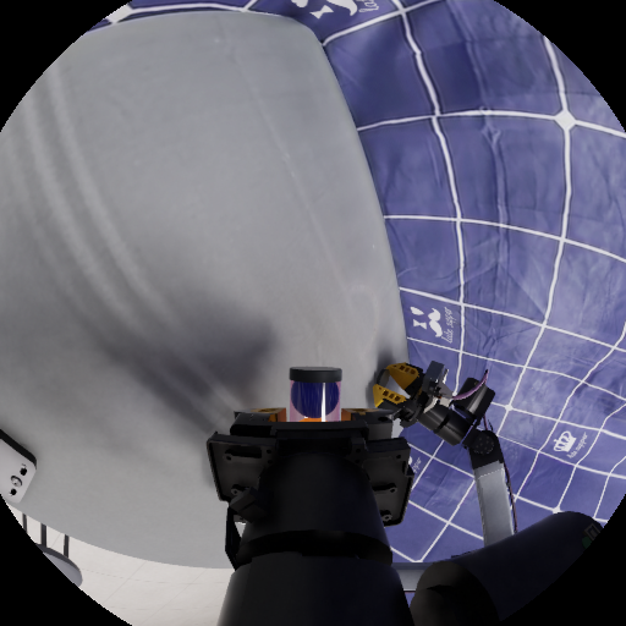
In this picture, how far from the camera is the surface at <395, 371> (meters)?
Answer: 0.446 m.
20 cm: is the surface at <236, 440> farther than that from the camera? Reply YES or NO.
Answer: NO
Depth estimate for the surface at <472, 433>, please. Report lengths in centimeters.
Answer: Its depth is about 32.9 cm.
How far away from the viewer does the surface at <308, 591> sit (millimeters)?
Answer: About 32 mm.
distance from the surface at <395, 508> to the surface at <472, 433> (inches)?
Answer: approx 13.1 in
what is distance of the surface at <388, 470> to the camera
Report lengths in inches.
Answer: About 4.1 in from the camera.
